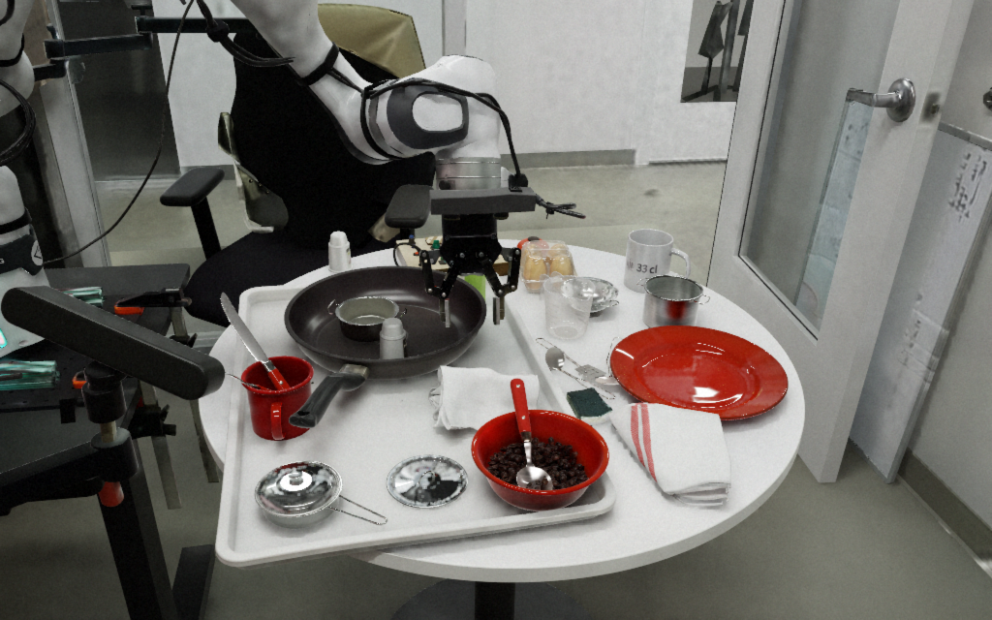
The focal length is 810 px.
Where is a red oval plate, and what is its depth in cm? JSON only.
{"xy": [692, 380], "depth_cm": 120.9}
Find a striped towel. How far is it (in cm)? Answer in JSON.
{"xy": [672, 437], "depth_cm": 102.2}
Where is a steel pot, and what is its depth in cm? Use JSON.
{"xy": [682, 302], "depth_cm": 130.9}
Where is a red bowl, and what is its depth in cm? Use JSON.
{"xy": [494, 435], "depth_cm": 100.9}
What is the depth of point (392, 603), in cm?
175.5
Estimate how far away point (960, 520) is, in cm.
194.6
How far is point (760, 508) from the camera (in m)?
2.050
